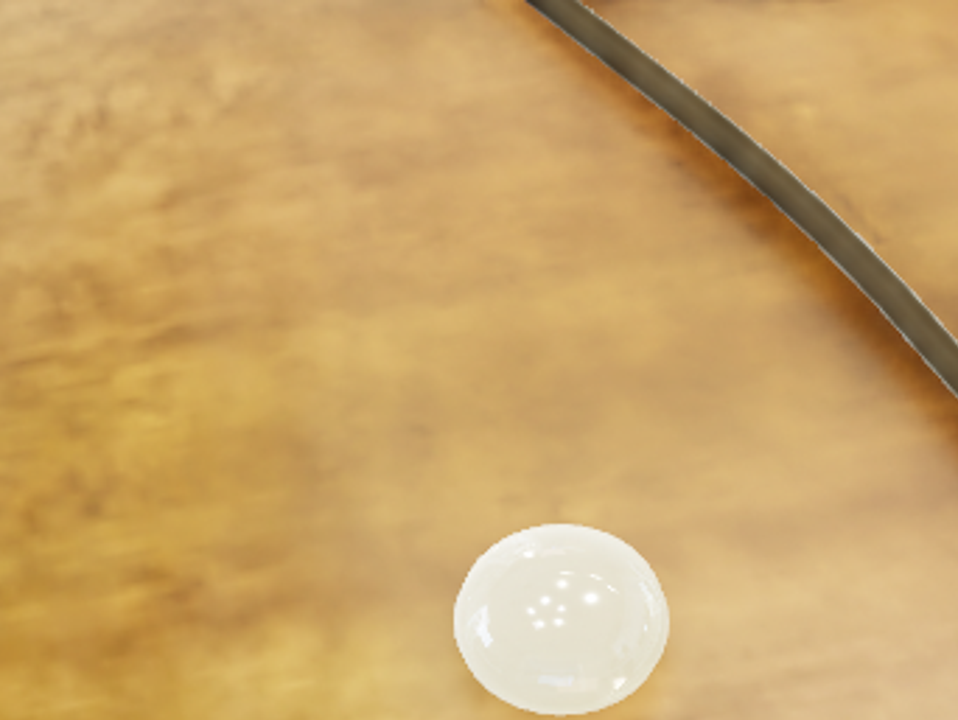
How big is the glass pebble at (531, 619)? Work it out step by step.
Real span ≈ 2.2 cm
Edges: (453, 619), (669, 619)
Span in the image = 669 - 453 = 216 px
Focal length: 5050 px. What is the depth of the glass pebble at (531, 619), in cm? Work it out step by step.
Depth = focal length × real span / span in the image = 5050 × 2.2 / 216 = 51.4 cm
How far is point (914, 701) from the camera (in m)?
0.51
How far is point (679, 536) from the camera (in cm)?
52.2
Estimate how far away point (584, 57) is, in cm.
56.2
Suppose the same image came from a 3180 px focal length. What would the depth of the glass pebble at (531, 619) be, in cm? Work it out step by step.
Depth = focal length × real span / span in the image = 3180 × 2.2 / 216 = 32.4 cm
